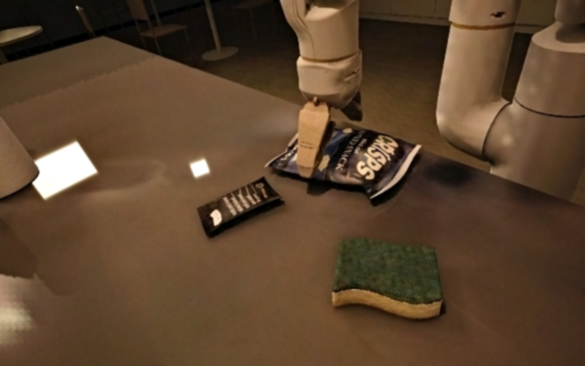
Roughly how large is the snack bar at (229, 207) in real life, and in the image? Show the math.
Actual size ≈ 11.7 cm
Edge pixels: (201, 221), (272, 187)
Apparent size = √((272 − 201)² + (221 − 187)²) = 79 px
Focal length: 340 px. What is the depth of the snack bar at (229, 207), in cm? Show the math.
Depth = focal length × actual size / apparent size = 340 × 11.7 / 79 = 50.4 cm
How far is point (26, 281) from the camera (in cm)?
45.3
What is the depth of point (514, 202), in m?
0.448
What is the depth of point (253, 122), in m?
0.734
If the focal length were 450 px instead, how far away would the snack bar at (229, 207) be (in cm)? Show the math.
Depth = focal length × actual size / apparent size = 450 × 11.7 / 79 = 66.6 cm
